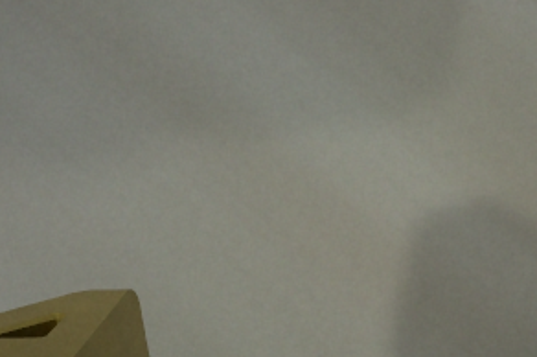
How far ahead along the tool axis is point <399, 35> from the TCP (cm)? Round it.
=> Approx. 15 centimetres
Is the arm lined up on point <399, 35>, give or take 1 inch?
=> No
